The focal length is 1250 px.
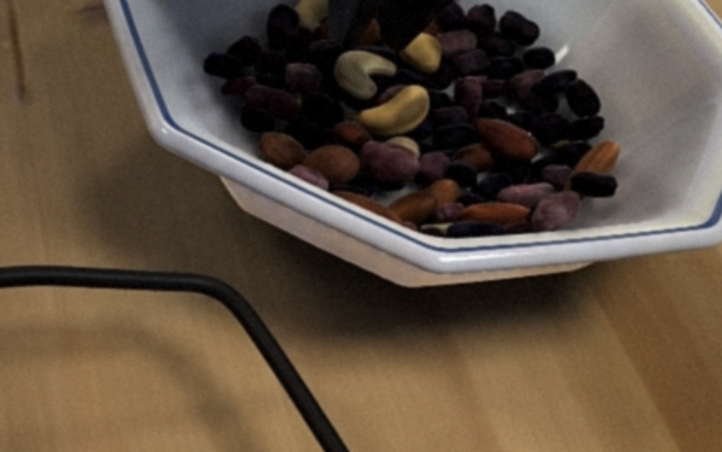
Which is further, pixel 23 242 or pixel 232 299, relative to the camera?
pixel 23 242

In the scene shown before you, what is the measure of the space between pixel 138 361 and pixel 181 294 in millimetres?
23

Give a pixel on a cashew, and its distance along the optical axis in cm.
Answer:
(360, 85), 33.7 cm

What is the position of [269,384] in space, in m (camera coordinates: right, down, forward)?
(-0.021, 0.036, 0.283)

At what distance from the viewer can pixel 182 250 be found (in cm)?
30.8

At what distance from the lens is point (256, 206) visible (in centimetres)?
29.6

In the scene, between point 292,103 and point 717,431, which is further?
point 292,103

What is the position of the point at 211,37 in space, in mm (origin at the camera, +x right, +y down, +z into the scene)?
(-40, -50, 335)

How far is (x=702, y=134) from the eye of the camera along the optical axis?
1.034 feet

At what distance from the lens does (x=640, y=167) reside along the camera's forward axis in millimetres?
327

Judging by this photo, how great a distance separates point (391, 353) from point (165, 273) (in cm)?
6.5

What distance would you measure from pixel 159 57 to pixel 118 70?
72 mm

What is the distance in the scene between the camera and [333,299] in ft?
1.005

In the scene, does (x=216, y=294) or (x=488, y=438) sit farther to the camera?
(x=488, y=438)

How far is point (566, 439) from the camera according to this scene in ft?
0.946

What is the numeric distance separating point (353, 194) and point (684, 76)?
10.1 centimetres

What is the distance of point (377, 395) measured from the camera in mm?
287

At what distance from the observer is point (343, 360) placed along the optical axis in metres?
0.293

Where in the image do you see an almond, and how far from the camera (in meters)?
(508,144), 0.336 meters
